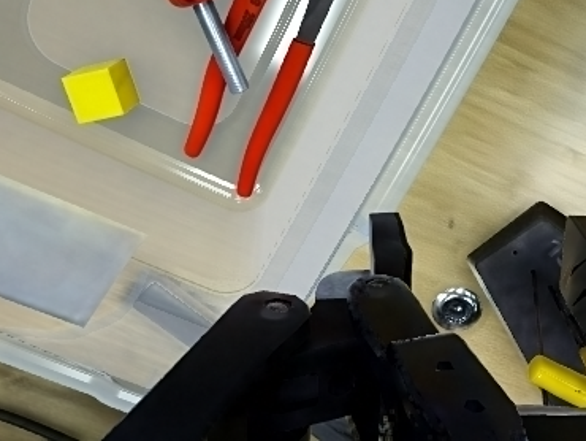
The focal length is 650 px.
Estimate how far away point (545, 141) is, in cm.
37.1
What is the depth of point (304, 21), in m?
0.331
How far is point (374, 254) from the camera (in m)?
0.139
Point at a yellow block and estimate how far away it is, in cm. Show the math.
Location: (89, 102)
Endpoints: (69, 102), (132, 80)
Apparent size = sqrt((132 - 69)**2 + (102 - 80)**2) = 67 px
Actual size ~ 3.3 cm
Distance = focal length * actual size / apparent size = 650 * 3.3 / 67 = 32.0 cm
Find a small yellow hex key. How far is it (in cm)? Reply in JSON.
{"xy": [556, 381], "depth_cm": 28.2}
